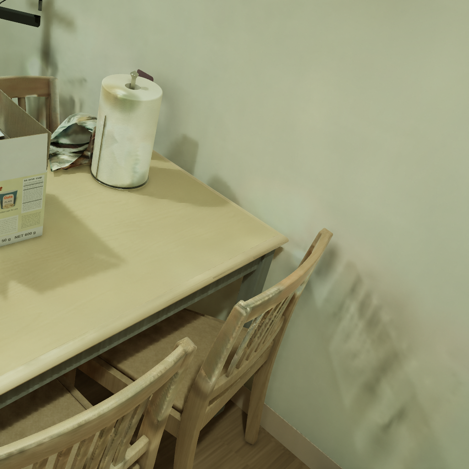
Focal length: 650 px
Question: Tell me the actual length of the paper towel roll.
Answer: 0.28 meters

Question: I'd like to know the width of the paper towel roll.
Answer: 0.16 meters

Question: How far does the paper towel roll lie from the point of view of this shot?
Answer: 1.77 meters

